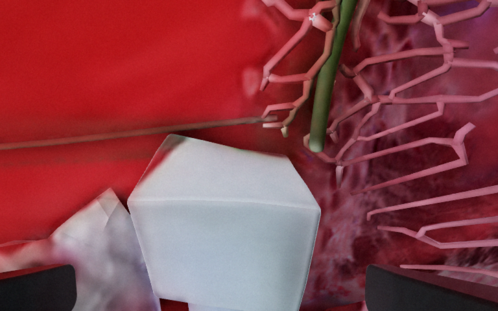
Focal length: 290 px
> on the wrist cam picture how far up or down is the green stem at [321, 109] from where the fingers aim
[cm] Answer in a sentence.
In the wrist camera image, the vertical offset of the green stem at [321, 109] from the gripper's pointing line is 4.2 centimetres up.
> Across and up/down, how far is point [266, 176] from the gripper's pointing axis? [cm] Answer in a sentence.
The in-plane displacement from the gripper axis to point [266, 176] amounts to 1.2 centimetres right and 2.2 centimetres up.
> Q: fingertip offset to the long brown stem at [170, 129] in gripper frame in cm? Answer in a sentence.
Relative to the gripper's fingertips, the long brown stem at [170, 129] is positioned 2.3 centimetres left, 3.5 centimetres up and 4.4 centimetres forward.
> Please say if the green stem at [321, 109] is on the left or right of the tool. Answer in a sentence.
The side of the gripper that the green stem at [321, 109] is on is the right.
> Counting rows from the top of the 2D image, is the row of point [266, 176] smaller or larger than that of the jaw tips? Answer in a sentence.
The row number is smaller for point [266, 176].
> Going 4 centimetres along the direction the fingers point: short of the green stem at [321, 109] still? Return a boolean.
false
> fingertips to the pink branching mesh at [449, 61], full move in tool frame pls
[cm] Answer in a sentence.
Seen from the gripper's frame, the fingertips reach the pink branching mesh at [449, 61] by moving 6.5 centimetres right, 5.6 centimetres up and 2.0 centimetres forward.
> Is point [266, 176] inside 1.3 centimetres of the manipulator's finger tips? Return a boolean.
false
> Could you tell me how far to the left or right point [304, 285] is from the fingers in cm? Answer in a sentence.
Measured left/right from the fingertips, point [304, 285] sits 2.3 centimetres right.
